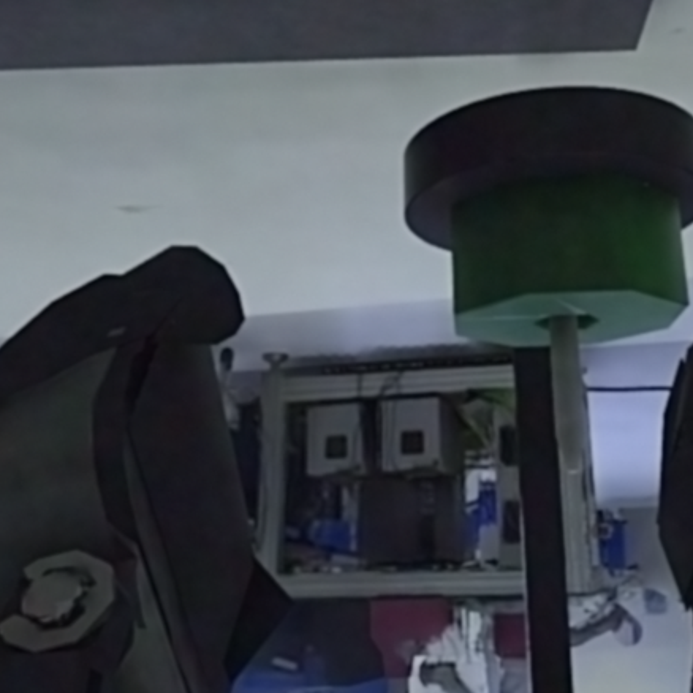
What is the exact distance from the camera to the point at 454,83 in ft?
0.89

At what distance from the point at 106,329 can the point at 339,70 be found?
0.633 feet

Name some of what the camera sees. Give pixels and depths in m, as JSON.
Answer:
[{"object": "green weight", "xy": [602, 241], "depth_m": 0.139}]

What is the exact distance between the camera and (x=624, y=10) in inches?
8.31

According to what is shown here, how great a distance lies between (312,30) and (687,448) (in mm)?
161

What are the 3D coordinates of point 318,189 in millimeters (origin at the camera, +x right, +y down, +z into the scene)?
(-10, -64, 360)

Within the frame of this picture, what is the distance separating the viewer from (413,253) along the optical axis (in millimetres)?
441

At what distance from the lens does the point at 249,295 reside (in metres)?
0.52

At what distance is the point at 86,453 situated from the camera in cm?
8.4

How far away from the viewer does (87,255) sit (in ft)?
1.48

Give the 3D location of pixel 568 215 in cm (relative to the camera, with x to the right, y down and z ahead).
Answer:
(3.6, -2.1, 14.1)

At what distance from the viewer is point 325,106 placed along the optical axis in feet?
0.95

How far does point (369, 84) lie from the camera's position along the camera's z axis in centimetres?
27.5
